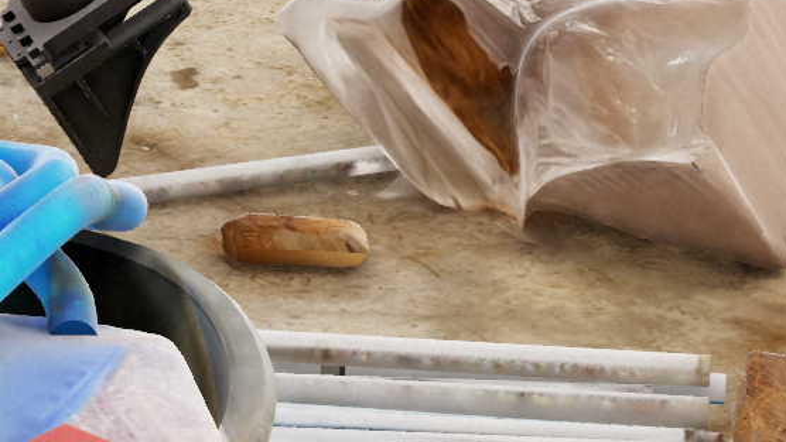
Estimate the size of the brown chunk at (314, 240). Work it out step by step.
Actual span ≈ 8.6 cm
Edge pixels: (222, 236), (371, 243)
Span in the image = sqrt((371 - 222)^2 + (243 - 236)^2) = 149 px
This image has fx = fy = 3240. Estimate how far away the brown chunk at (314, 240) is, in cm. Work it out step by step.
Distance = focal length * actual span / span in the image = 3240 * 8.6 / 149 = 187.0 cm
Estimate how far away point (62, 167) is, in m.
1.362
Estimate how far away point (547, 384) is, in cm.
167.1
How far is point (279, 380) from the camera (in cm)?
165.8
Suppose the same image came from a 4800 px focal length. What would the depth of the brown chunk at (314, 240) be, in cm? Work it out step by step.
Distance = focal length * actual span / span in the image = 4800 * 8.6 / 149 = 277.0 cm
